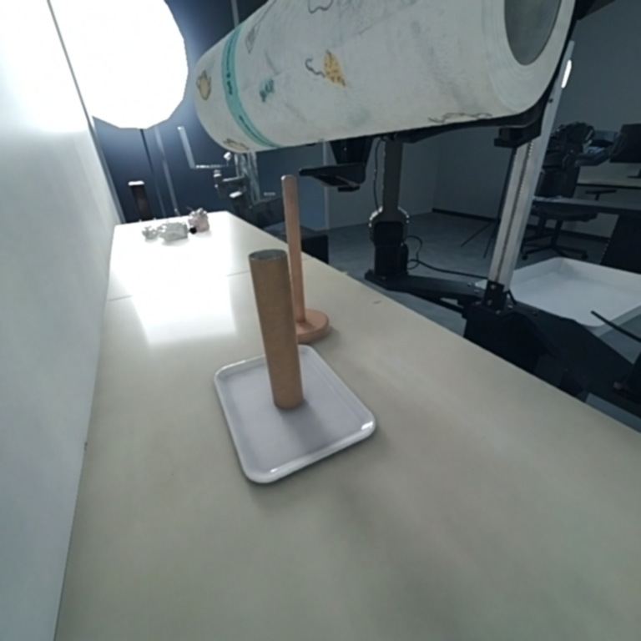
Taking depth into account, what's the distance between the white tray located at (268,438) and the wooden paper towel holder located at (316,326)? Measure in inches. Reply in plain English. The straight-line distance between the white tray located at (268,438) and the wooden paper towel holder located at (316,326) is 11.4 inches.
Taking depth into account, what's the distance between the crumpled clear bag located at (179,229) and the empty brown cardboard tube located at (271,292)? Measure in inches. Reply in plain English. The straight-line distance between the crumpled clear bag located at (179,229) and the empty brown cardboard tube located at (271,292) is 51.8 inches.
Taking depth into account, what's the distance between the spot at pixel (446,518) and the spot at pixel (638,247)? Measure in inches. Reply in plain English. The straight-line distance between the spot at pixel (446,518) and the spot at pixel (638,247) is 42.8 inches.
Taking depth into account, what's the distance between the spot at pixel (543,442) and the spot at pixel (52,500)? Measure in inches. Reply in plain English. The straight-line distance between the spot at pixel (543,442) and the spot at pixel (52,500) is 23.5 inches.
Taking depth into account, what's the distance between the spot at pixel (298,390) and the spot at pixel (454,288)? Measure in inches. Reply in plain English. The straight-line distance between the spot at pixel (298,390) and the spot at pixel (454,288) is 20.9 inches.
